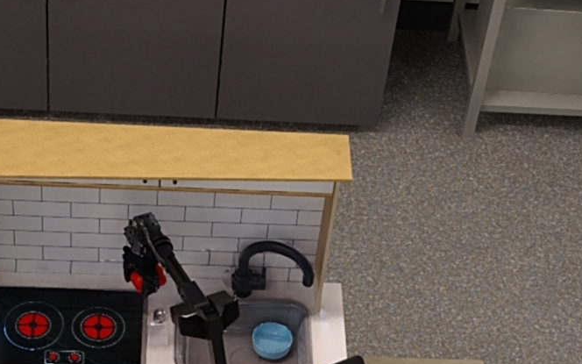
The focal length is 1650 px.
In camera coordinates, the blue bowl near (278, 346) has a depth of 3.22 m.
Point (86, 208) appears at a camera distance of 3.10 m.
Between the shaker near (159, 323) and point (303, 89), the nearer to the camera turns out to be the shaker near (159, 323).
Of point (266, 234) and point (50, 63), the more distant from the viewpoint is point (50, 63).
In camera coordinates, point (2, 74) has a depth of 4.20 m.
The 3D distance between the shaker near (159, 323) and the blue bowl near (278, 346) comes to 0.27 m.
